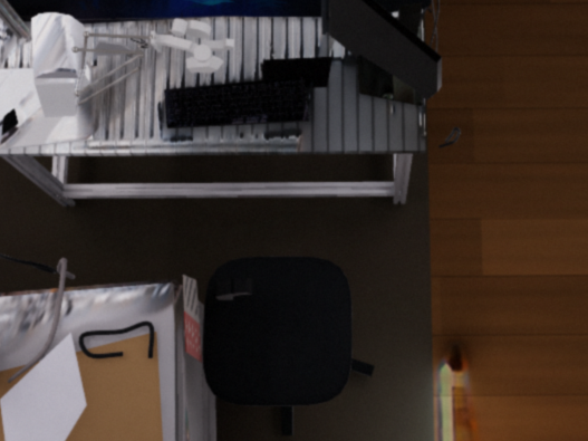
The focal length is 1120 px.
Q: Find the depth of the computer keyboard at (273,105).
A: 2.98 metres
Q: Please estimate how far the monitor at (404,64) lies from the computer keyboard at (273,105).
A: 0.40 metres
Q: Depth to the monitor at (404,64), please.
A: 2.78 metres
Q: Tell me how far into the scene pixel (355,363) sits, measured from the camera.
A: 3.55 metres
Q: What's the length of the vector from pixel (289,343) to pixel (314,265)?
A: 0.23 metres
